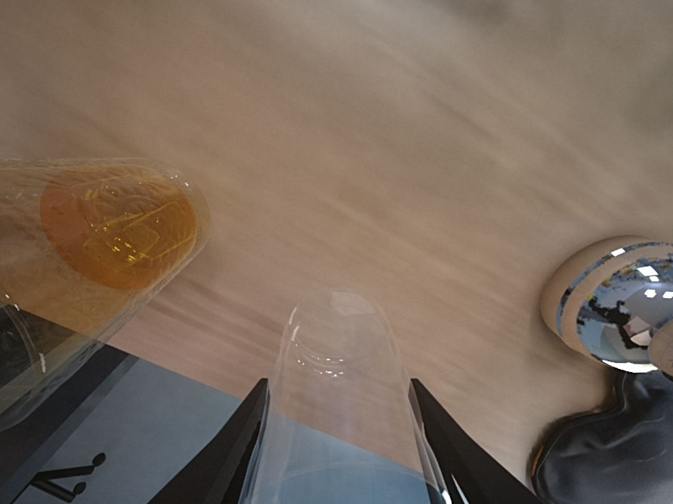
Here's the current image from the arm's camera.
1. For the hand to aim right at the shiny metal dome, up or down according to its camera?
Up.
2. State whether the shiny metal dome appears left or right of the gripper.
Right.
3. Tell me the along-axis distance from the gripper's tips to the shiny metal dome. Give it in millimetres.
Around 31 mm.
